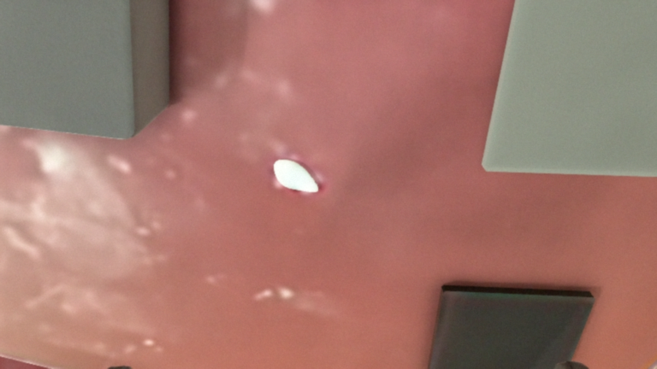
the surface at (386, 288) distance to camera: 15.0cm
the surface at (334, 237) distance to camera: 14.1cm
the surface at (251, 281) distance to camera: 15.0cm
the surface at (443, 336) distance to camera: 15.5cm
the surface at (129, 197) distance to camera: 13.5cm
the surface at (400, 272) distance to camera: 14.7cm
